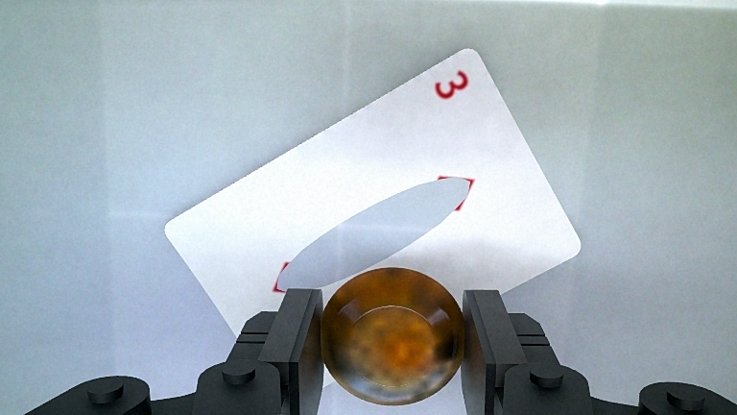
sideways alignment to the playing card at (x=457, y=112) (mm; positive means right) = 15
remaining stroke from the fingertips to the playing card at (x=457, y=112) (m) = 0.039
